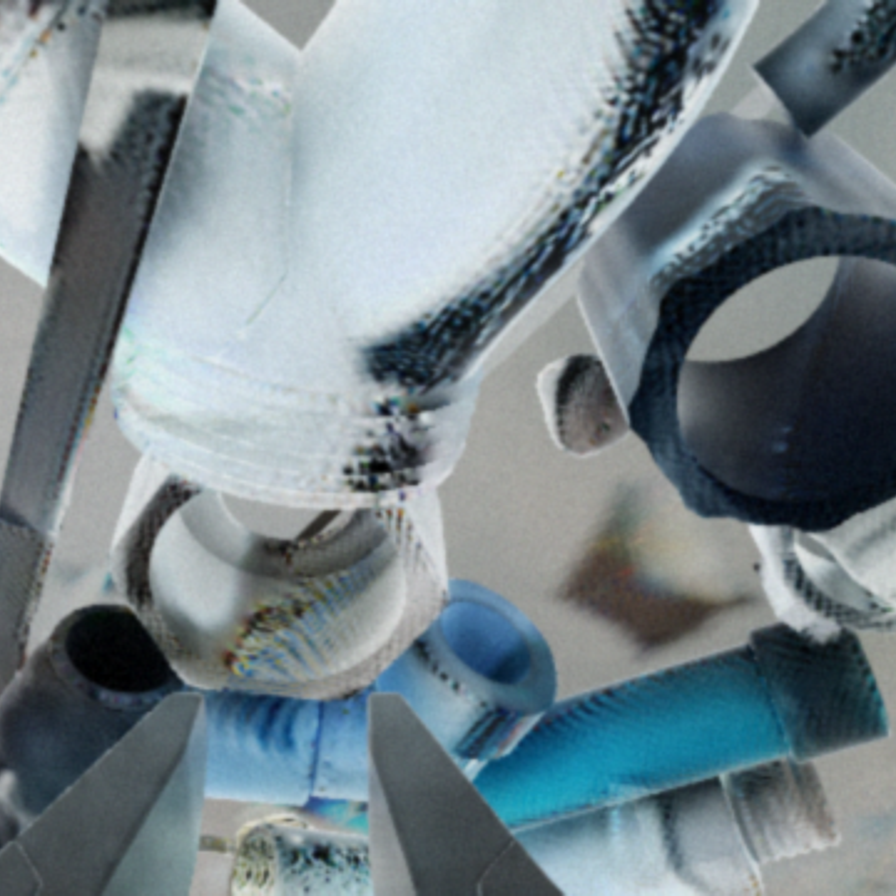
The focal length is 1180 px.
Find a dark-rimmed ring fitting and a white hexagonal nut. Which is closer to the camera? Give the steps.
Dark-rimmed ring fitting: pixel (879, 421), depth ≈ 15.3 cm
White hexagonal nut: pixel (289, 628), depth ≈ 19.2 cm
Depths: 15.3 < 19.2
Closer to the camera: dark-rimmed ring fitting
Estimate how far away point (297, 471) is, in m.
0.14
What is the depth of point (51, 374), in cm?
14.4
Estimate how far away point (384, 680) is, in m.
0.19
